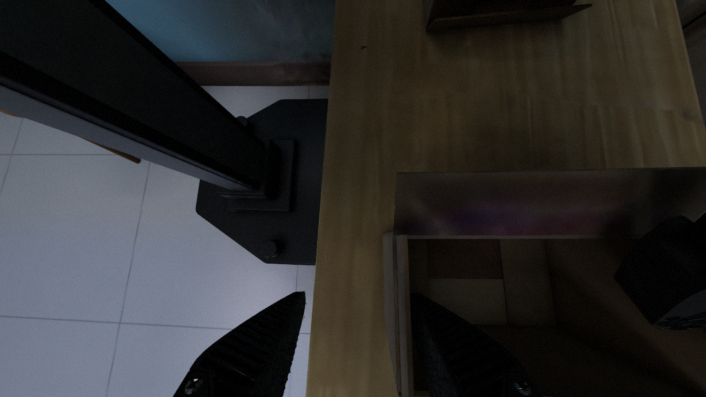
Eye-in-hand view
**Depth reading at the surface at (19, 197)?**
1162 mm

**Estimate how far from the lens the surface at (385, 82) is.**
300 mm

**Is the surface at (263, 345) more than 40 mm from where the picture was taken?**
yes

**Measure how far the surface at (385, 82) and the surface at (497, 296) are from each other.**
286 mm

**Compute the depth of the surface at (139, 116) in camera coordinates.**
312 mm

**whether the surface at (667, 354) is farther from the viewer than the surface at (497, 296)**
no

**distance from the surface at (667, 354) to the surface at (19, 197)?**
2167 mm

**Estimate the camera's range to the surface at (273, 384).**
81 mm

